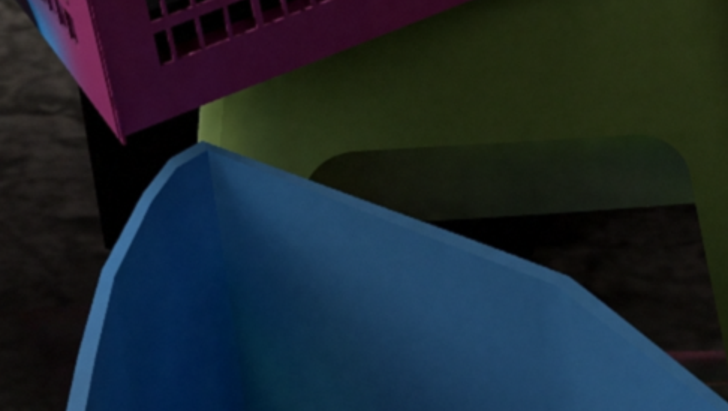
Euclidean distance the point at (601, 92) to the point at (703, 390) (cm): 28
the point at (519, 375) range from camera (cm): 187
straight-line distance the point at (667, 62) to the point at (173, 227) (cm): 24
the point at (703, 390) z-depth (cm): 175
